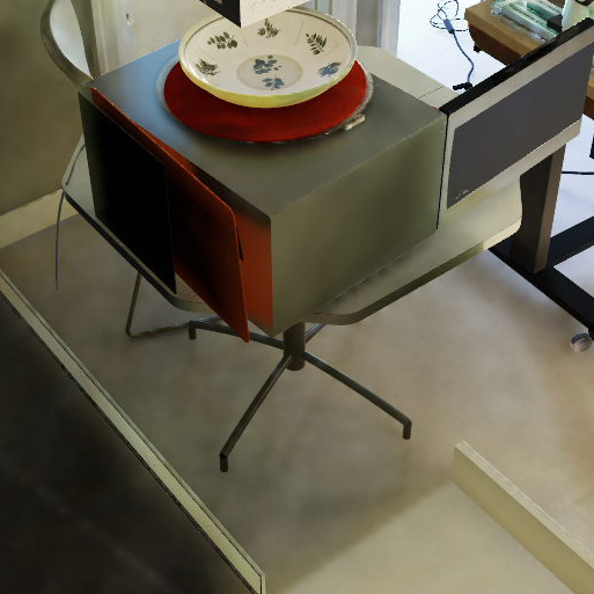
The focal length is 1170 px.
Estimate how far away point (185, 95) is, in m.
2.174
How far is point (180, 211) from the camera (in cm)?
207.7
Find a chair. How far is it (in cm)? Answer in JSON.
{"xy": [71, 43], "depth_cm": 300.1}
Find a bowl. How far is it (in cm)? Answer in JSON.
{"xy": [315, 64], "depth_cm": 221.3}
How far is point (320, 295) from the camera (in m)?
2.118
